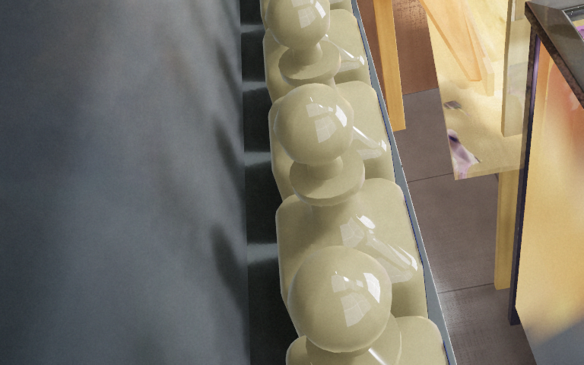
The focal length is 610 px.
Prompt: Is it the case that the surface at (303,295) is closer to the camera than the surface at (172,167)? Write 1 for yes and 0 for no.
Response: 1

Prompt: Say the depth of the surface at (1,77). Use inches.
Response: 6.6

Prompt: What's the distance to the surface at (109,106) from the camera position? Use inches.
Response: 9.5

